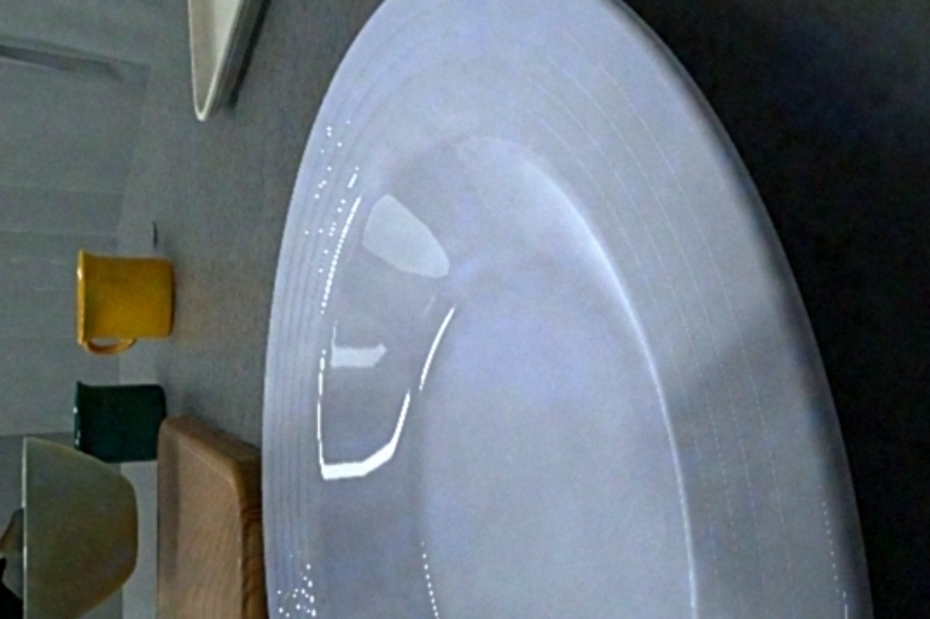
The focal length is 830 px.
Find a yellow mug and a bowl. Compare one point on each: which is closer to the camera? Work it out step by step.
Yellow mug: pixel (118, 282), depth ≈ 67.3 cm
Bowl: pixel (82, 523), depth ≈ 51.5 cm
Compare the depths: 51.5 < 67.3
Closer to the camera: bowl
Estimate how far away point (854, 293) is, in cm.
11.5
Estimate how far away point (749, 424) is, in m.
0.089
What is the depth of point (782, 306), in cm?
8.2
